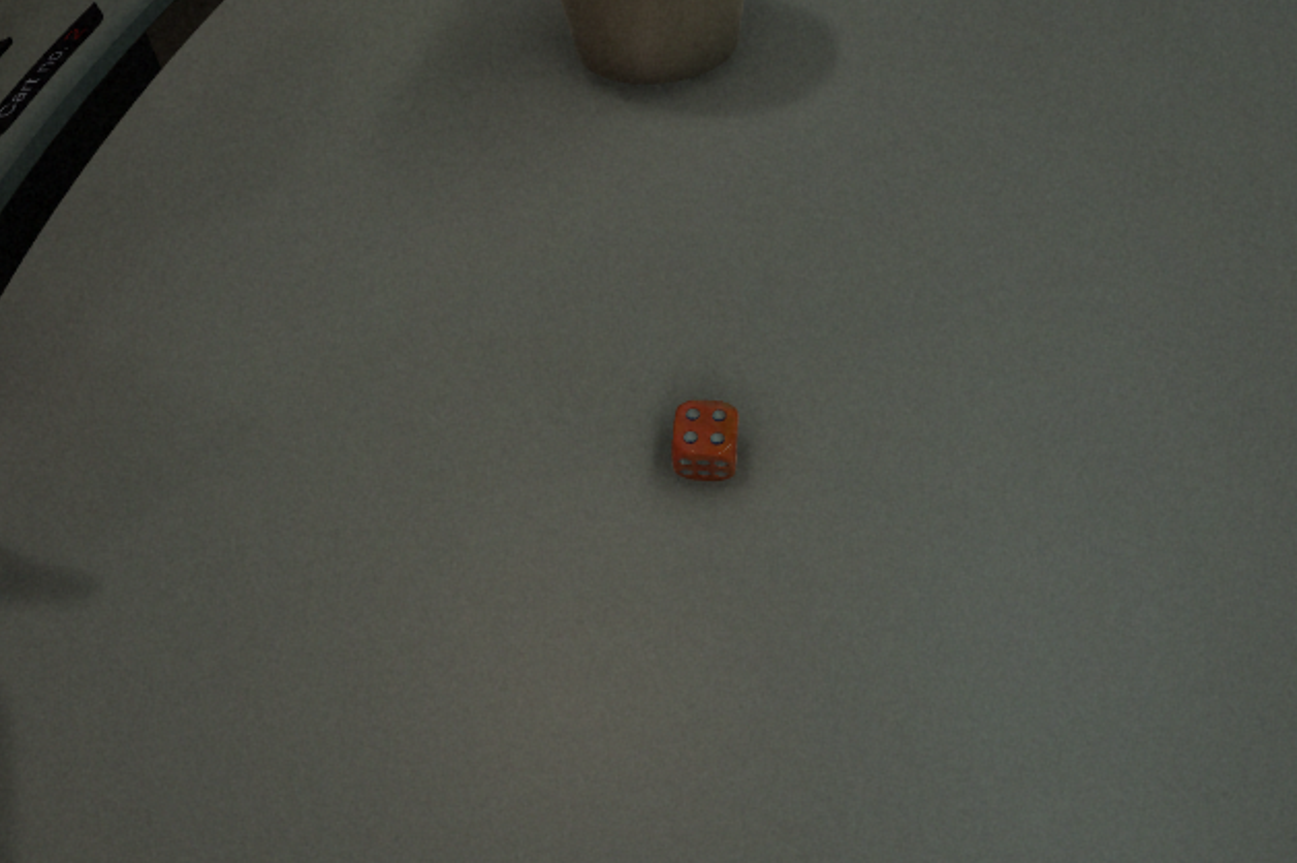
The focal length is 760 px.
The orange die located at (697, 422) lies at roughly 14.0 cm from the camera.
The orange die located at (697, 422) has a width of 1.2 cm.
